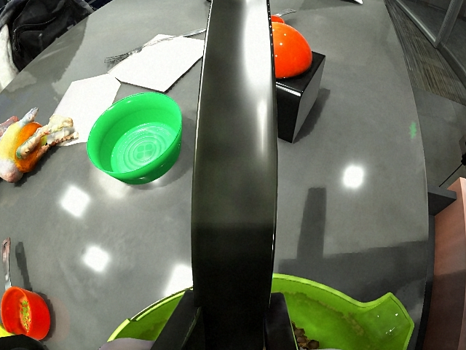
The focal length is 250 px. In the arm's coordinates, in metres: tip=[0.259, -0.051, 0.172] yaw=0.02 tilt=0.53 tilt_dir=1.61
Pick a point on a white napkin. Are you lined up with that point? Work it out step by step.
White napkin: pixel (183, 52)
Spot straight below the gripper: (247, 309)
Offset right in the picture ≈ -0.123 m
Offset up in the picture ≈ 0.399 m
Picture right, in the arm's axes = (cos(yaw), sin(yaw)) = (cos(0.02), sin(0.02)) = (1.000, 0.020)
Picture up, in the arm's axes = (-sin(yaw), cos(yaw)) = (-0.020, 1.000)
Move = offset right × picture right + offset up × picture up = -0.123 × (1.000, 0.020) + 0.399 × (-0.020, 1.000) = (-0.131, 0.397) m
Goal = tip + move = (0.259, -0.051) + (-0.131, 0.397) = (0.128, 0.346) m
Length of the move = √((-0.131)² + 0.397²) = 0.418 m
Lined up (within 0.02 m)? 0.418 ≥ 0.02, so no
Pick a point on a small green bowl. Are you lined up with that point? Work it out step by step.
Small green bowl: pixel (129, 134)
Spot straight below the gripper: (247, 309)
Offset right in the picture ≈ -0.162 m
Offset up in the picture ≈ 0.199 m
Picture right, in the arm's axes = (cos(yaw), sin(yaw)) = (cos(0.02), sin(0.02)) = (1.000, 0.020)
Picture up, in the arm's axes = (-sin(yaw), cos(yaw)) = (-0.020, 1.000)
Move = offset right × picture right + offset up × picture up = -0.162 × (1.000, 0.020) + 0.199 × (-0.020, 1.000) = (-0.166, 0.196) m
Goal = tip + move = (0.259, -0.051) + (-0.166, 0.196) = (0.093, 0.145) m
Length of the move = √((-0.166)² + 0.196²) = 0.257 m
Lined up (within 0.02 m)? 0.257 ≥ 0.02, so no
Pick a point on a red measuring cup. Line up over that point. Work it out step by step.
Red measuring cup: pixel (32, 313)
Spot straight below the gripper: (247, 309)
Offset right in the picture ≈ -0.216 m
Offset up in the picture ≈ -0.050 m
Picture right, in the arm's axes = (cos(yaw), sin(yaw)) = (cos(0.02), sin(0.02)) = (1.000, 0.020)
Picture up, in the arm's axes = (-sin(yaw), cos(yaw)) = (-0.020, 1.000)
Move = offset right × picture right + offset up × picture up = -0.216 × (1.000, 0.020) + (-0.050) × (-0.020, 1.000) = (-0.215, -0.054) m
Goal = tip + move = (0.259, -0.051) + (-0.215, -0.054) = (0.044, -0.105) m
Length of the move = √((-0.215)² + (-0.054)²) = 0.222 m
Lined up to begin with (within 0.02 m)? 0.222 ≥ 0.02, so no
